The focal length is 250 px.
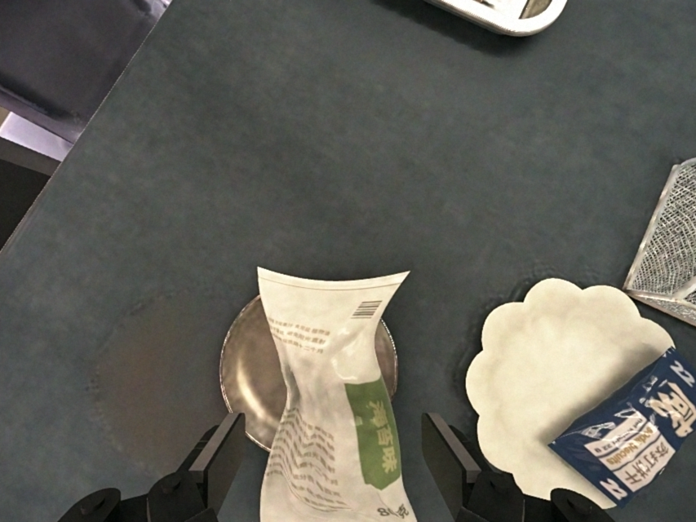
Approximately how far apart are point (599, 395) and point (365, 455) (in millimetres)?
198

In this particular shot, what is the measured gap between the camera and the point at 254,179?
7.98 inches

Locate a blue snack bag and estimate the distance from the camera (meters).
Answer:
[627, 426], 0.191 meters

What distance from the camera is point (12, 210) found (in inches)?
9.94

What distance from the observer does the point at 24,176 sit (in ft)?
0.81

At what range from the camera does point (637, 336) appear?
0.21m

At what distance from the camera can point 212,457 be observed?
0.09 m

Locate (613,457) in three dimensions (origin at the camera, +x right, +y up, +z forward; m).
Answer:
(0.179, -0.135, 0.189)

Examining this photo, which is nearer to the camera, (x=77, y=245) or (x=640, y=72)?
(x=77, y=245)

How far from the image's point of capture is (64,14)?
26.1 centimetres

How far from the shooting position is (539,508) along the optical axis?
80 millimetres

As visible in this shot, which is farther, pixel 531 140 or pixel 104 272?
pixel 531 140

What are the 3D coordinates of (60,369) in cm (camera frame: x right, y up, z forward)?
(-23.4, -8.8, 18.3)

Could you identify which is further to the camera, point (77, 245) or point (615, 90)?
point (615, 90)

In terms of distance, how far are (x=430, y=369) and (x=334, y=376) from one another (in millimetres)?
100

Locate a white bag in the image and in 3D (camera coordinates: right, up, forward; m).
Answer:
(343,456), at (-0.005, -0.113, 0.145)

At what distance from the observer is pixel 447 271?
21.2 cm

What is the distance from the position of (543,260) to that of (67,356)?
0.40 meters

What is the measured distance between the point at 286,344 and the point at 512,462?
7.56 inches
